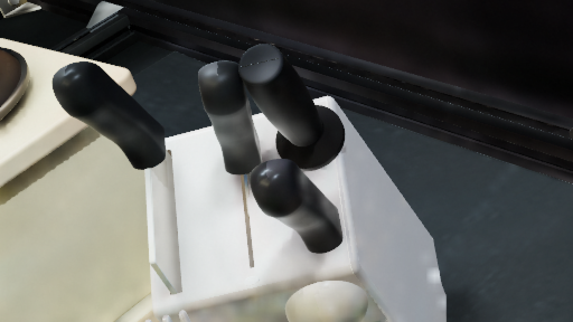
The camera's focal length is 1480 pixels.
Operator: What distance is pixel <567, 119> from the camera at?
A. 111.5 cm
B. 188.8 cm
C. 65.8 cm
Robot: C. 65.8 cm
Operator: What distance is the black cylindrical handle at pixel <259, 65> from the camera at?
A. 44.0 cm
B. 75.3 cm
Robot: A. 44.0 cm
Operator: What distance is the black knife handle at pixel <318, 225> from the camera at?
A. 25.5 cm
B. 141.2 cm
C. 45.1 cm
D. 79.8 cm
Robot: C. 45.1 cm
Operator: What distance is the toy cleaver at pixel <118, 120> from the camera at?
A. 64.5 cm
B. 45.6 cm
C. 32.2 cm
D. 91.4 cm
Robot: B. 45.6 cm
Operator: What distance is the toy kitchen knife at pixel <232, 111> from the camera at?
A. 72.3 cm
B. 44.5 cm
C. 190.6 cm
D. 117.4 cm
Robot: B. 44.5 cm
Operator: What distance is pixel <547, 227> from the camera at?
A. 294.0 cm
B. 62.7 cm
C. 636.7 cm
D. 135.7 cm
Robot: B. 62.7 cm
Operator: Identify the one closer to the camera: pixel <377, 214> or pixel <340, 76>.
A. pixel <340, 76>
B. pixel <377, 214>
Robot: B. pixel <377, 214>
